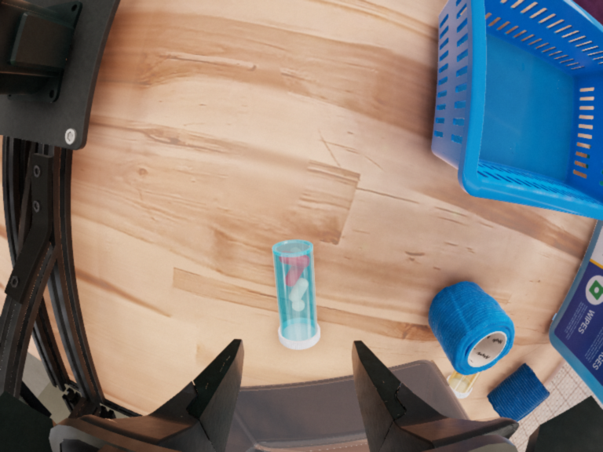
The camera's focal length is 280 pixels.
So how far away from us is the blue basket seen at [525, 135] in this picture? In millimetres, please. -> 137 millimetres
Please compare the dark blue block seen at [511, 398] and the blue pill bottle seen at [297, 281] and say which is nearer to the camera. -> the blue pill bottle
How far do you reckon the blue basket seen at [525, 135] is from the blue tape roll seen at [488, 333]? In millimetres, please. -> 127 millimetres
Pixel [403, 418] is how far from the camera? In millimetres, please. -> 67 millimetres
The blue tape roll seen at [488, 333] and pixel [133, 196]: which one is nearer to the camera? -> the blue tape roll seen at [488, 333]
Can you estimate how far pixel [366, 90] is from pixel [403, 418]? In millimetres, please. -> 149 millimetres
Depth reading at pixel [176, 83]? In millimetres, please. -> 136 millimetres
